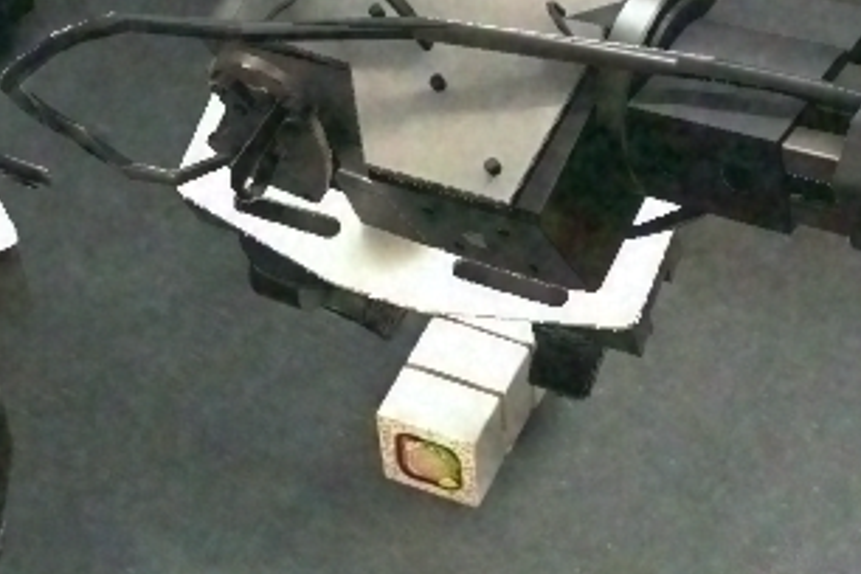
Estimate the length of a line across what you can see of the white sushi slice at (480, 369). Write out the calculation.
Real size: about 4.7 cm
Endpoints: (430, 323), (528, 413)
Size in the image = sqrt((528 - 430)^2 + (413 - 323)^2) = 133 px
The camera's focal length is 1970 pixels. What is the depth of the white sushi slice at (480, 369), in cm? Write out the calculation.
Distance from the camera = focal length * real size / size in the image = 1970 * 4.7 / 133 = 69.6 cm
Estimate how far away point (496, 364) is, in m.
0.66
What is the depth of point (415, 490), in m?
0.68
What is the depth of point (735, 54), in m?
0.39
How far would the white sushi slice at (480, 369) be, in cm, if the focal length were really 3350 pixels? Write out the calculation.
Distance from the camera = focal length * real size / size in the image = 3350 * 4.7 / 133 = 118.4 cm
